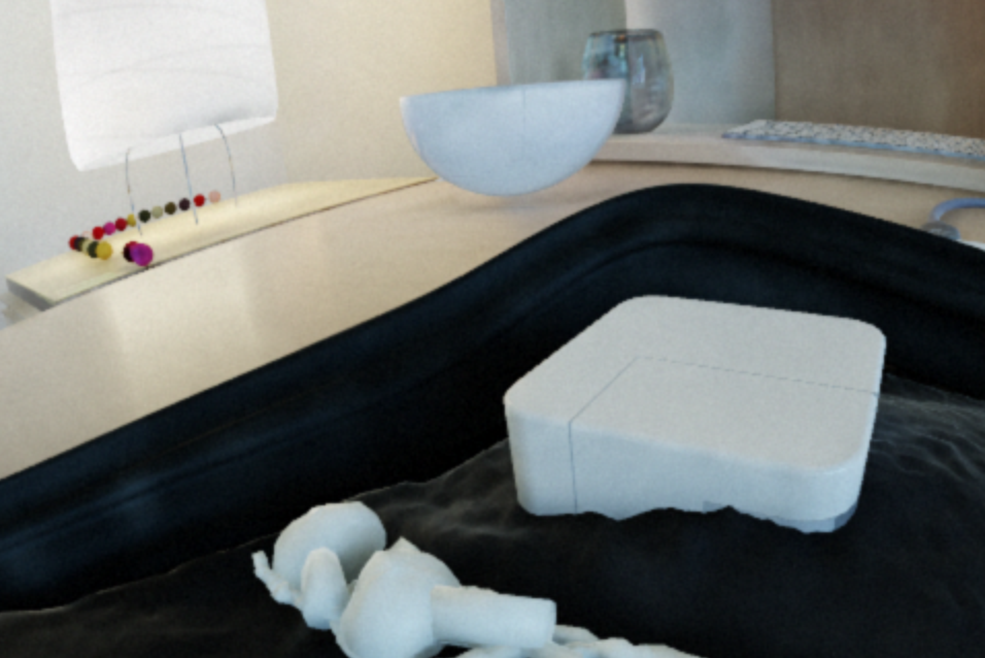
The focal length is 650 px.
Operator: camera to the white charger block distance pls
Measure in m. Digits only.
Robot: 0.073
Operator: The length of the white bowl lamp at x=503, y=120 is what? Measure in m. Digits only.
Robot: 0.126
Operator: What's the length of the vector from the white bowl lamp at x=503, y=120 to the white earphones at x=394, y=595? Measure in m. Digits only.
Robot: 0.329
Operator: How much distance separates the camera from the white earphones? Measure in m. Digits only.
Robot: 0.059
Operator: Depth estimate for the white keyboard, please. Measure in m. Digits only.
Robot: 0.499
